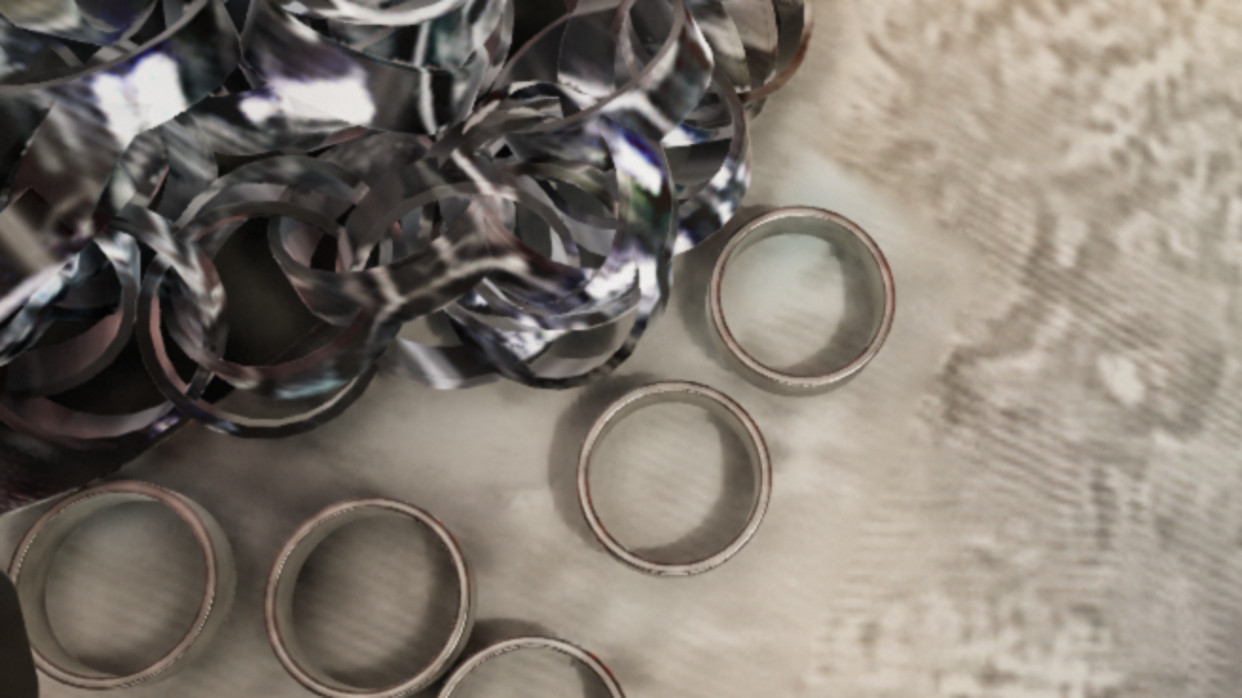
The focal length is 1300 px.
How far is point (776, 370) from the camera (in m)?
0.257
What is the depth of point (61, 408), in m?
0.245
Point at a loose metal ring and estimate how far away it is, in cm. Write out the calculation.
Pixel: (73, 507)
Edge pixels: (96, 483), (155, 682)
Size in the image = sqrt((155 - 96)^2 + (682 - 483)^2) = 208 px
Physical size: about 3.8 cm
Depth = focal length * physical size / size in the image = 1300 * 3.8 / 208 = 23.8 cm
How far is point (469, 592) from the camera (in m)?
0.242
